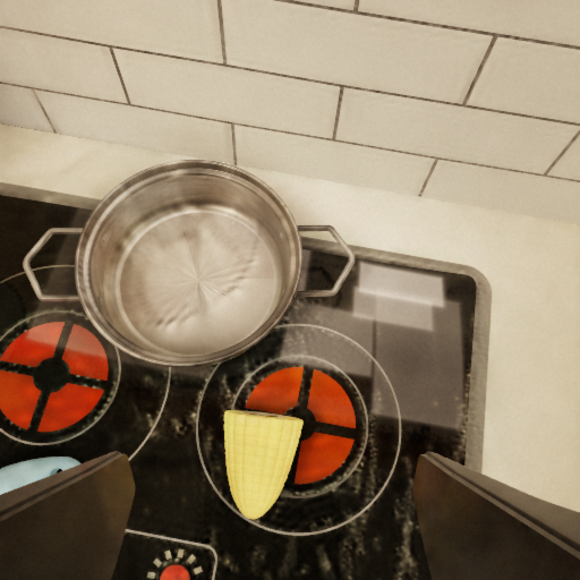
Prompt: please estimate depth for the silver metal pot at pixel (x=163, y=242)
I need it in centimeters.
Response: approximately 27.7 centimeters

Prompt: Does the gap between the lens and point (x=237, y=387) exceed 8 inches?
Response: yes

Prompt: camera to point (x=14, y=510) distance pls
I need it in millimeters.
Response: approximately 68 millimeters

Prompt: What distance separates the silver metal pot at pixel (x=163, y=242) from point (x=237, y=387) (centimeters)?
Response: approximately 8.1 centimeters

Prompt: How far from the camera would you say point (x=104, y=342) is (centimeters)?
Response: approximately 26.0 centimeters

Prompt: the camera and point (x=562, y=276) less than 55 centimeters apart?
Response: yes

